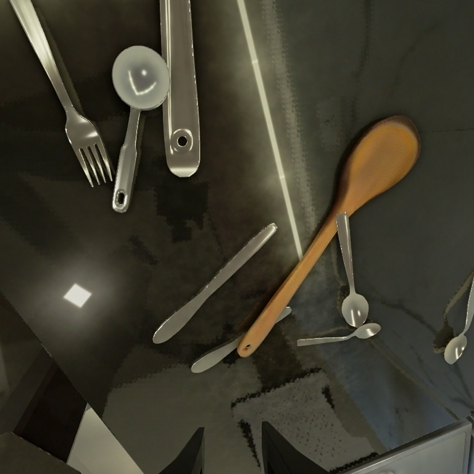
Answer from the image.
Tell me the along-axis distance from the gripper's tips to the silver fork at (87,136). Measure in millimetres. about 89 millimetres
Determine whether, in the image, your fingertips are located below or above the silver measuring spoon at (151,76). below
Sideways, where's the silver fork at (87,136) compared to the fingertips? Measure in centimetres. left: 11.6 centimetres
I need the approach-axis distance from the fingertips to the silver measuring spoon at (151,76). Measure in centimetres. about 8.0 centimetres
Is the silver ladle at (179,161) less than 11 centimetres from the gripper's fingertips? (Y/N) N
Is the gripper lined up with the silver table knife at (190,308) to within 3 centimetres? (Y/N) N
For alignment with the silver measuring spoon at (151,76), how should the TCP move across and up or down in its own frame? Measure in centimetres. left: 6.1 centimetres; up: 22.2 centimetres
